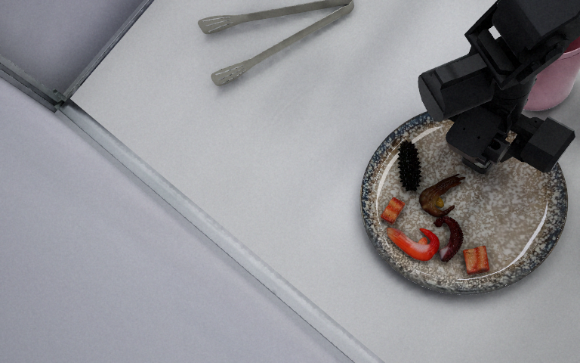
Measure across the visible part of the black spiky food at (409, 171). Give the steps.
Physical span ≈ 7.7 cm
Edges: (406, 140), (412, 190)
Apparent span = sqrt((412 - 406)^2 + (190 - 140)^2) = 50 px
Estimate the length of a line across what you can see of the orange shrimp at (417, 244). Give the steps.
Physical span ≈ 6.1 cm
Edges: (394, 243), (439, 245)
Apparent span = sqrt((439 - 394)^2 + (245 - 243)^2) = 45 px
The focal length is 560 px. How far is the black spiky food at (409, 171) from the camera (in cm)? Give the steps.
Distance from the camera = focal length * physical span / apparent span = 560 * 7.7 / 50 = 86.2 cm
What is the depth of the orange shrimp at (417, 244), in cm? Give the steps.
Distance from the camera = focal length * physical span / apparent span = 560 * 6.1 / 45 = 75.9 cm
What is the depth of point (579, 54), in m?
0.690
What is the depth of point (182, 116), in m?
0.976
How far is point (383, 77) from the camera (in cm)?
90.4
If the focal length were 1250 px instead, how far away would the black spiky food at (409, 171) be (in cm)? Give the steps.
Distance from the camera = focal length * physical span / apparent span = 1250 * 7.7 / 50 = 192.5 cm
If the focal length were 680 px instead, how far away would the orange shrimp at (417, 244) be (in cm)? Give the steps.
Distance from the camera = focal length * physical span / apparent span = 680 * 6.1 / 45 = 92.2 cm
